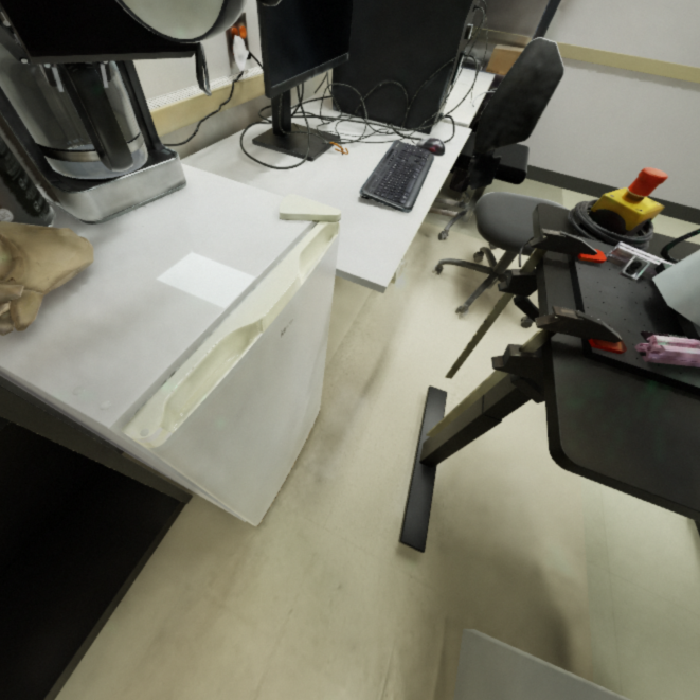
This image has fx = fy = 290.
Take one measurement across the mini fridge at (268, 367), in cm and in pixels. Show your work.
Physical size ≈ 44.7 cm
Edges: (188, 479), (334, 276)
Apparent size = √((334 − 188)² + (479 − 276)²) = 250 px
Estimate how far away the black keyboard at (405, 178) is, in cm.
94.1
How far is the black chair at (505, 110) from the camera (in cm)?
135.7
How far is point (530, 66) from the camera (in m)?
1.20
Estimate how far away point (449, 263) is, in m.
1.70
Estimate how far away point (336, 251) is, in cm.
56.9
